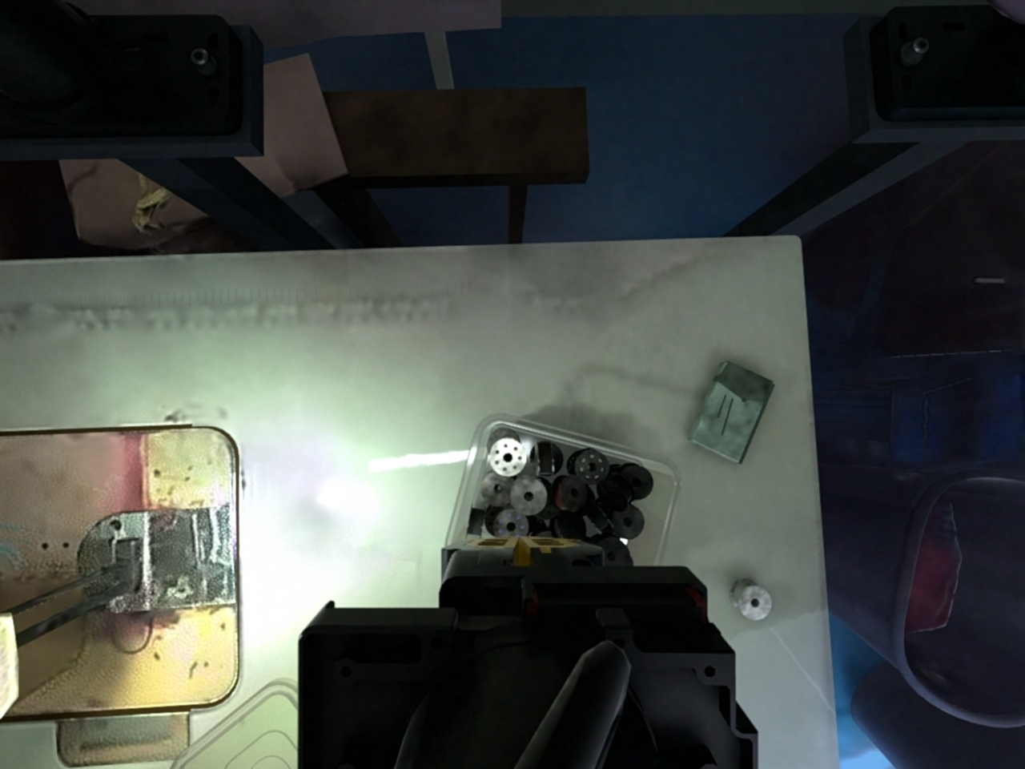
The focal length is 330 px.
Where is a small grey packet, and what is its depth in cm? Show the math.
Pixel: (727, 402)
Opposite edges: (714, 452), (749, 370)
Apparent size = sqrt((749 - 714)^2 + (452 - 370)^2) = 89 px
True size ≈ 5.9 cm
Distance = focal length * true size / apparent size = 330 * 5.9 / 89 = 21.9 cm
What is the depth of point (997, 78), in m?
0.212
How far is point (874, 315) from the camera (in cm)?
66.6
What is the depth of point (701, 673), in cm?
7.2
